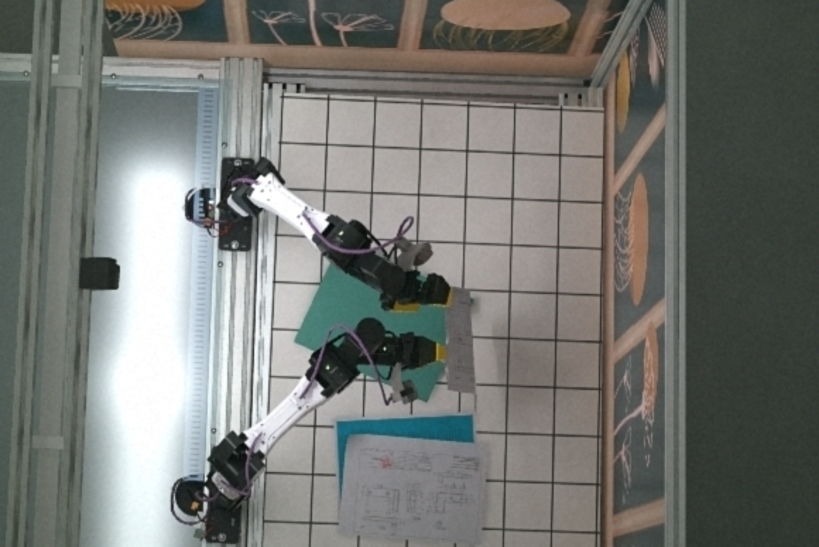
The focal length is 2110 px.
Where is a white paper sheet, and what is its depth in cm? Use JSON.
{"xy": [437, 471], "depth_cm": 439.0}
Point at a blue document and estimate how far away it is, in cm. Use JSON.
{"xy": [417, 424], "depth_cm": 440.6}
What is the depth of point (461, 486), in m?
4.388
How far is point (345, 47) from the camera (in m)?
4.426
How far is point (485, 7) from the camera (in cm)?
412.6
